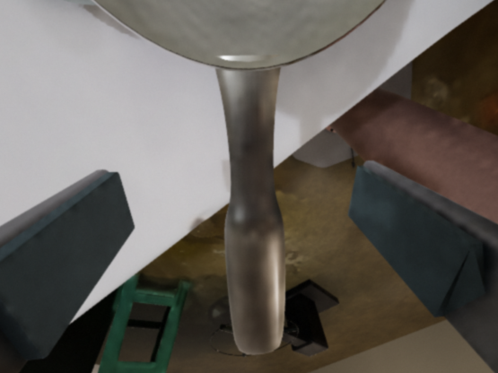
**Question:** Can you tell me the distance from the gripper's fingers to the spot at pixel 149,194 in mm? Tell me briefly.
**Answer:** It's 104 millimetres.

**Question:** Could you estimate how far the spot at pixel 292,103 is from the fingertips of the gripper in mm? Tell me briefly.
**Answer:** It measures 77 millimetres.

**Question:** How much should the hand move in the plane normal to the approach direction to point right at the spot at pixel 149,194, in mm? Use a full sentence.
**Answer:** Move the gripper 64 millimetres to the left and 34 millimetres down.

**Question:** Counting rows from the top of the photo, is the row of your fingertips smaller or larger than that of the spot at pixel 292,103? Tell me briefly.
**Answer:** The row number is larger for the fingertips.

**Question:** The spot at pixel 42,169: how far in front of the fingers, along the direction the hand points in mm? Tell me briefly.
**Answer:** Around 70 millimetres to go.

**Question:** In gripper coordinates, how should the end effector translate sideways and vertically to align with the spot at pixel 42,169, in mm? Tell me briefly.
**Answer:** You'd move 120 millimetres to the left and 12 millimetres down.

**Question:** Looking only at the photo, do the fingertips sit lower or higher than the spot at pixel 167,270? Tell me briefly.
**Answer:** The fingertips are higher in the photo.

